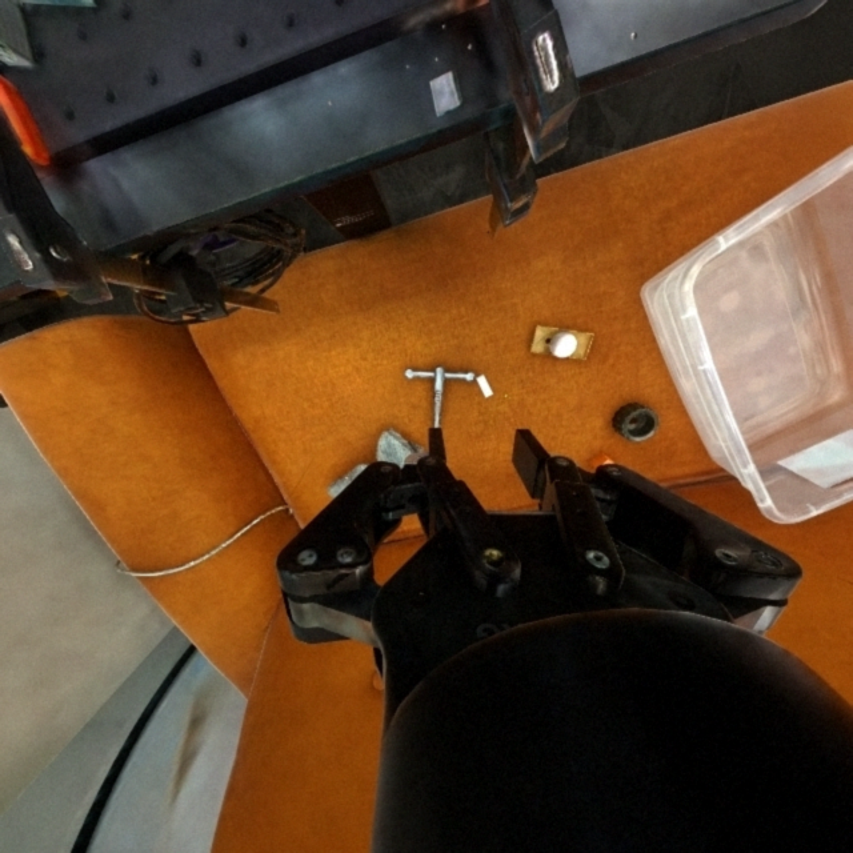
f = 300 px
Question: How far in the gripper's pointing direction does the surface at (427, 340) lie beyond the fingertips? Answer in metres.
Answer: 0.342 metres

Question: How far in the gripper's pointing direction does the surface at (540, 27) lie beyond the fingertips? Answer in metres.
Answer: 0.014 metres

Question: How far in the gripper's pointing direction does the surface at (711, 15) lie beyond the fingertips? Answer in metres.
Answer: 0.055 metres

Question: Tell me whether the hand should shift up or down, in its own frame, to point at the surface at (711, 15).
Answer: Up

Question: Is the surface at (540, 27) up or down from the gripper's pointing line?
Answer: Up

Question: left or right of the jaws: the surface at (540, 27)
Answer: Right

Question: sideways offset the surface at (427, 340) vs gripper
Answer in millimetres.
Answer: Left 26 millimetres

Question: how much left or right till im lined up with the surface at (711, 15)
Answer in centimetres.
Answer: Right 11.0 centimetres

